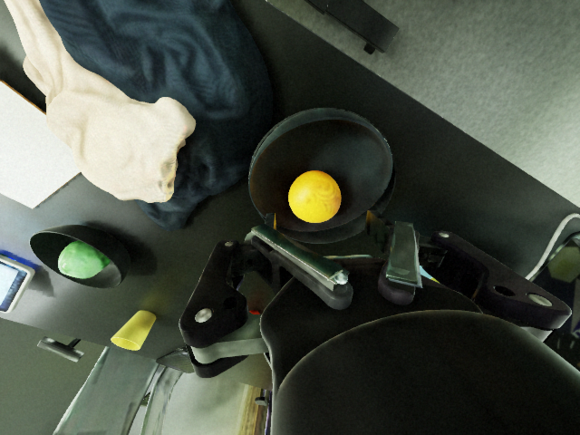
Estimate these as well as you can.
Q: What depth would a depth sensor at the camera report for the surface at (563, 97)?
A. 74.5 centimeters B. 41.8 centimeters
A: A. 74.5 centimeters
Q: What's the distance from my viewpoint to the beige cloth located at (123, 158)?
A. 60.2 centimeters B. 17.8 centimeters C. 32.7 centimeters
A: B. 17.8 centimeters
Q: depth from camera for the fruit located at (323, 192)
A. 21.3 centimeters B. 11.7 centimeters
A: A. 21.3 centimeters
